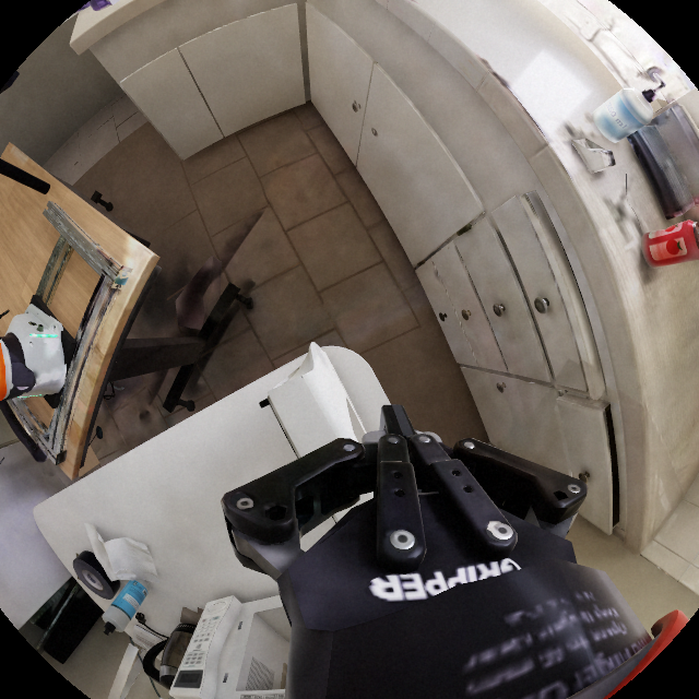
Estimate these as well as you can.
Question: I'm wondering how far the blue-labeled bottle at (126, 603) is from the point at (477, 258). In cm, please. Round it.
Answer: 125 centimeters

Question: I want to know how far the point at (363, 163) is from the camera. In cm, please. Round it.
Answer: 106 centimeters

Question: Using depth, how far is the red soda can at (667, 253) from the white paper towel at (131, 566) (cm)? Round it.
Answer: 130 centimeters

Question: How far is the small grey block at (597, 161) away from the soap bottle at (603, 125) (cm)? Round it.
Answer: 15 centimeters

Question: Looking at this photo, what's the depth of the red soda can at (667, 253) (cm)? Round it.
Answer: 26 centimeters

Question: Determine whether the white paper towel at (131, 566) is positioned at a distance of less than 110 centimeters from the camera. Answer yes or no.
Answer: Yes

